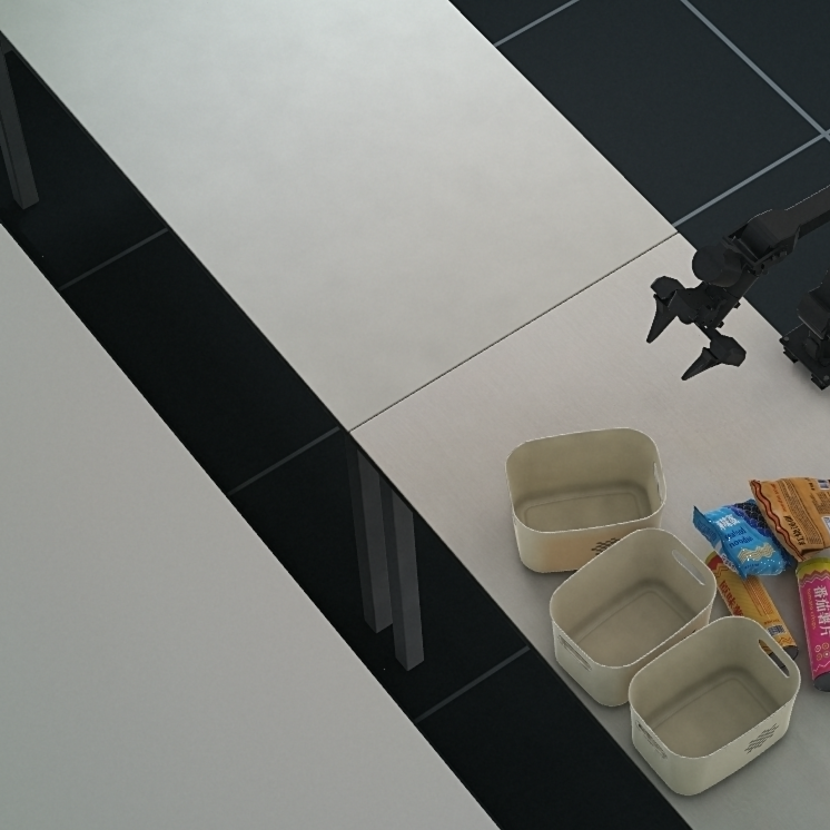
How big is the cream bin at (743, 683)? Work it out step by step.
Real span ≈ 27.3 cm
Edges: (642, 755), (783, 649)
Apparent span = √((783 - 642)² + (755 - 649)²) = 176 px
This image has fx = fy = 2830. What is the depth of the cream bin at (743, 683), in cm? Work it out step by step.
Depth = focal length × real span / apparent span = 2830 × 27.3 / 176 = 439.0 cm
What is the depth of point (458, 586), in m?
5.461
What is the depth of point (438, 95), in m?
5.180
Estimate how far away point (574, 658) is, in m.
4.408
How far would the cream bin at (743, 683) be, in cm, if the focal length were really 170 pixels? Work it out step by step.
Depth = focal length × real span / apparent span = 170 × 27.3 / 176 = 26.4 cm
